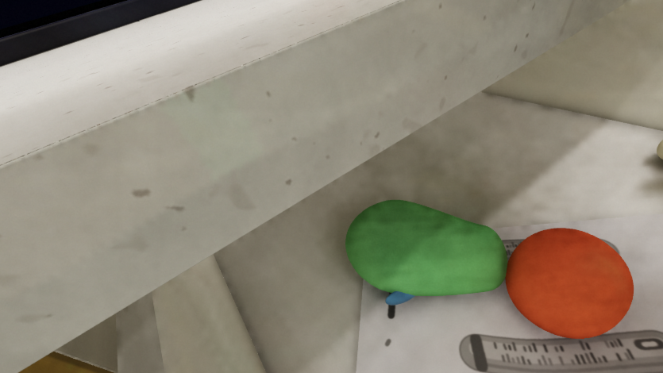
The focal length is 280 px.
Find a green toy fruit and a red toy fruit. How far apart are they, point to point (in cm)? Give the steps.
Green toy fruit: at (387, 255), depth ~ 15.2 cm
Red toy fruit: at (547, 275), depth ~ 12.9 cm
Difference across the image ~ 7.3 cm
Depth difference = 15.2 - 12.9 = 2.3 cm
Distance = sqrt(difference across the image**2 + depth difference**2) = sqrt(7.3**2 + 2.3**2) = 7.7 cm
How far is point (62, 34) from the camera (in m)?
0.194
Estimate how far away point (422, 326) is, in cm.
16.6
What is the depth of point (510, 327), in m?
0.156
